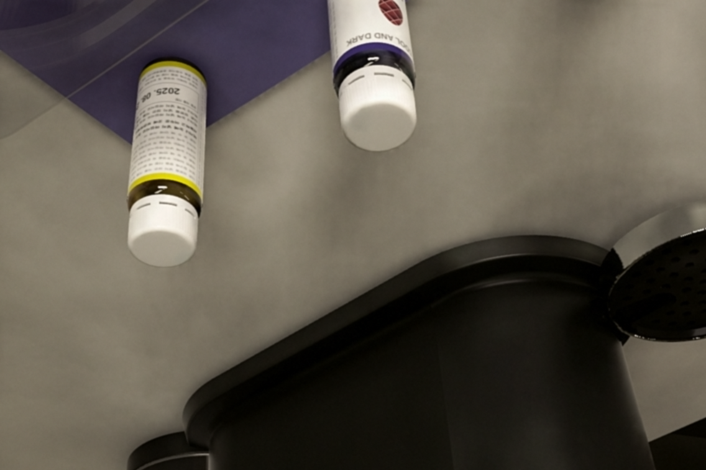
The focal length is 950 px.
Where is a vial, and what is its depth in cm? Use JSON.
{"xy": [166, 137], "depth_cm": 31.0}
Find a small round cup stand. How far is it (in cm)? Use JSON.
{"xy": [664, 277], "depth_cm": 42.1}
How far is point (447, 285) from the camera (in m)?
0.444
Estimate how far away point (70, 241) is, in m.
0.416
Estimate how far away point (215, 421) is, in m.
0.530
